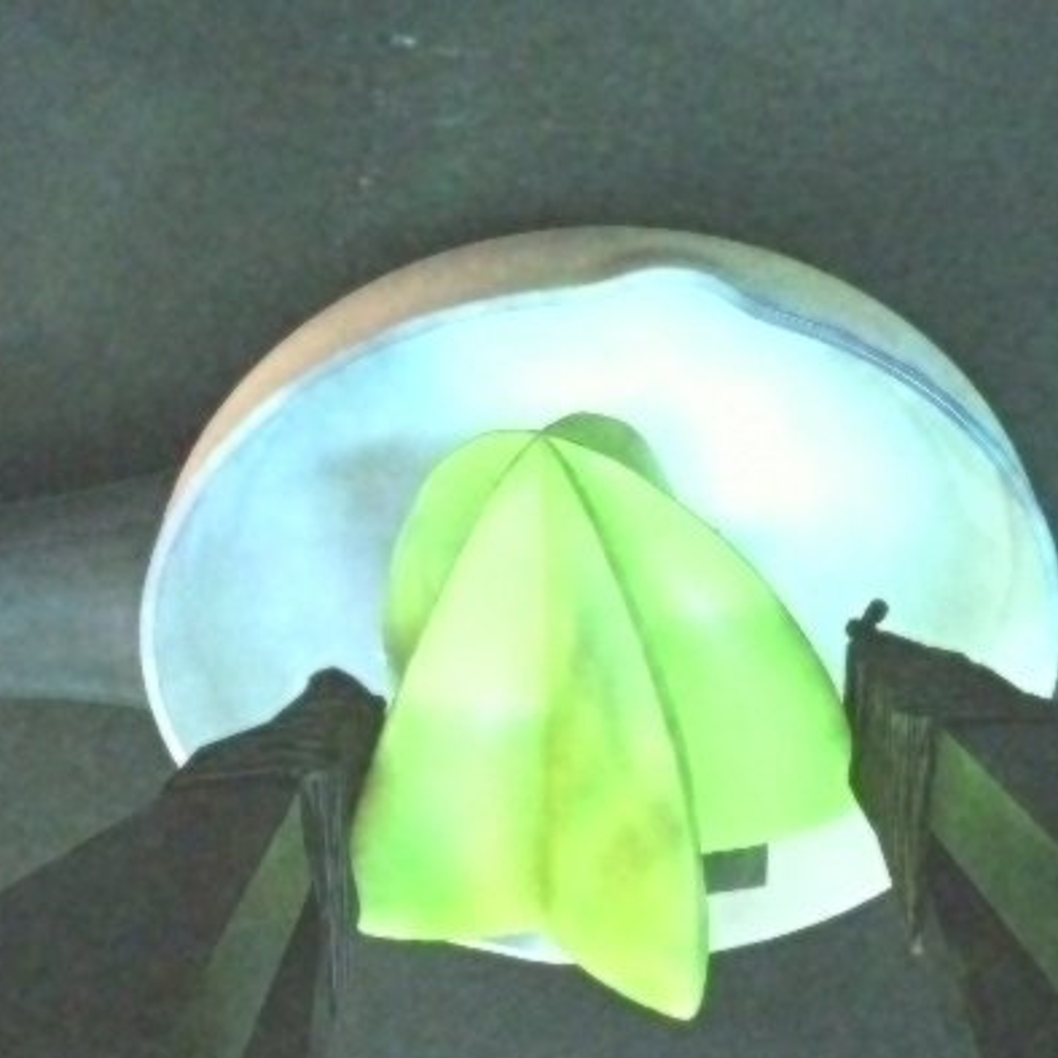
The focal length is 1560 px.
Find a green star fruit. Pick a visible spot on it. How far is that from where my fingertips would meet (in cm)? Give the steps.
Where the fingertips would meet: pixel (610, 681), depth: about 15.1 cm
Green star fruit: pixel (592, 635), depth: about 11.9 cm
Forward = object depth - fingertip depth = 11.9 - 15.1 = -3.2 cm
Right of the fingertips: about -0.2 cm
Down from the fingertips: about -0.3 cm
Distance = sqrt(forward^2 + right^2 + down^2) = sqrt((-3.2)^2 + (-0.2)^2 + (-0.3)^2) = 3.2 cm
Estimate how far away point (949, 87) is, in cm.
18.1
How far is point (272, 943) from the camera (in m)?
0.11
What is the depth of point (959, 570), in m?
0.22
